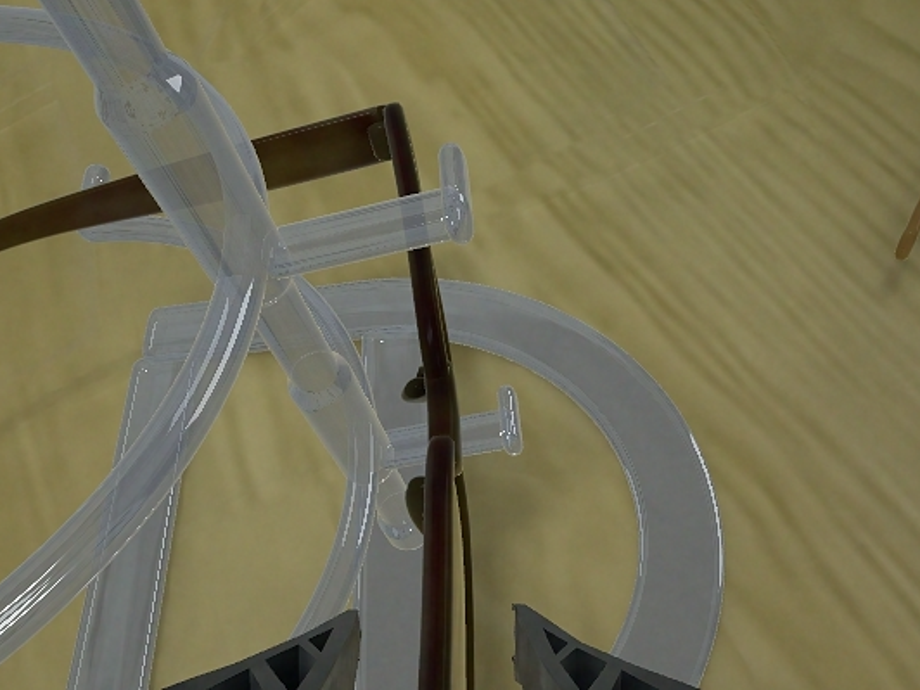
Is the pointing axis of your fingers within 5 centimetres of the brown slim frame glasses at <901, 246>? No
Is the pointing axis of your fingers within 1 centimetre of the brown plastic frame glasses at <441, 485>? No
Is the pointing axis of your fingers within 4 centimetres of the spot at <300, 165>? No
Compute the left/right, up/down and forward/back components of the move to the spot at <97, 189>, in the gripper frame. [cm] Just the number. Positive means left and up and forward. (7.4, 6.9, 7.3)
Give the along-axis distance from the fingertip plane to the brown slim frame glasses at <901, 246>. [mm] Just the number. 74
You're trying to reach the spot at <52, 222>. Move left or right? left
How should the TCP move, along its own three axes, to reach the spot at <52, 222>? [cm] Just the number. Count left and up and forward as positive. (8.4, 6.2, 7.4)
